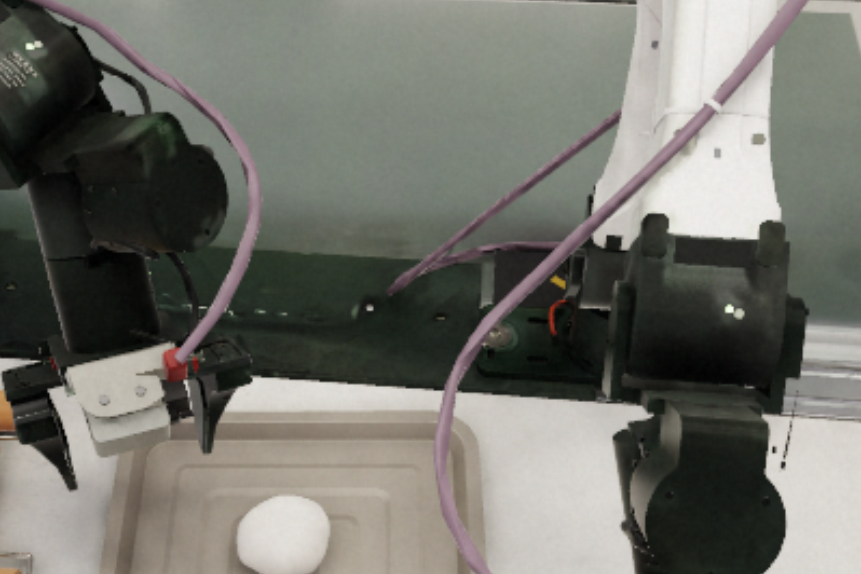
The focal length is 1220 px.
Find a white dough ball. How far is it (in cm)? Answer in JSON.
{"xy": [272, 527], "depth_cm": 81.1}
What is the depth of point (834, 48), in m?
1.18
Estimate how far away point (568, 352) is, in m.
0.93
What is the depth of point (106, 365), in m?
0.64
